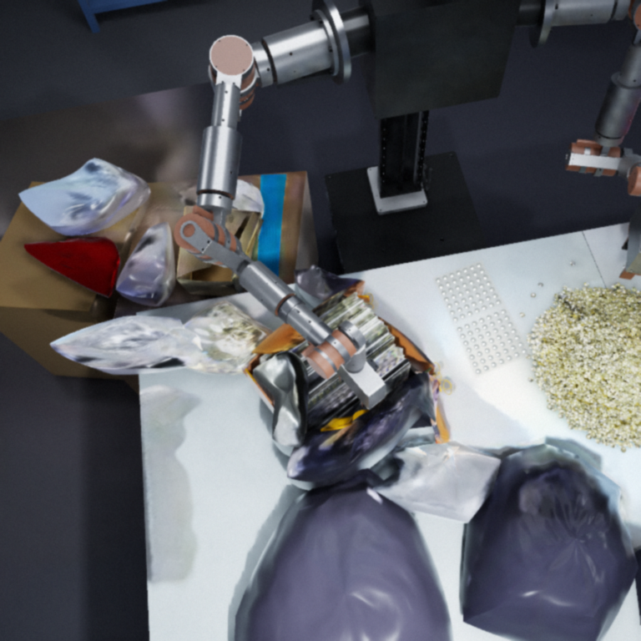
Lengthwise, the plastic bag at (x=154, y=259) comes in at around 0.24 m.
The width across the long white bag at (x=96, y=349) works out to 0.13 m.
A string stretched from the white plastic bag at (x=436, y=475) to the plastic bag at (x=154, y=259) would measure 1.00 m.
